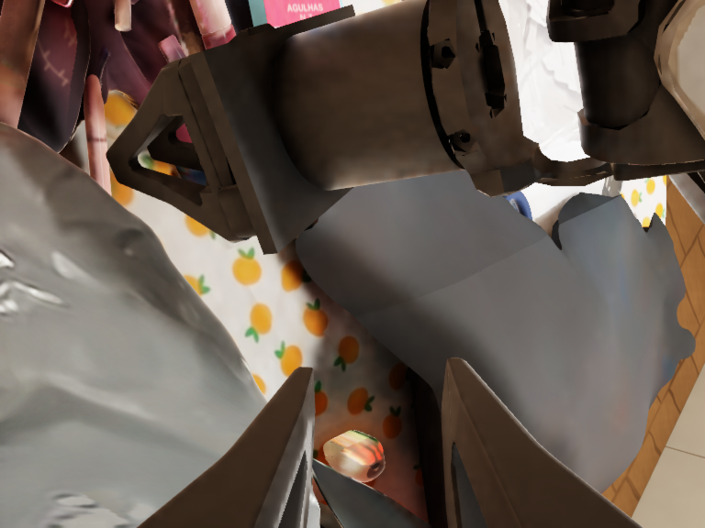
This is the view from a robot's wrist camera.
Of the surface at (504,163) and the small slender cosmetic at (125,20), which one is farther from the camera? The small slender cosmetic at (125,20)
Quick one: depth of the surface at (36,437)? ~23.3 centimetres
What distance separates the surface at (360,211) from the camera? ~36.0 centimetres
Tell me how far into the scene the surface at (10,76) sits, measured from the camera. ~23.7 centimetres
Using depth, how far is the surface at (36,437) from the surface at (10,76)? ~13.8 centimetres
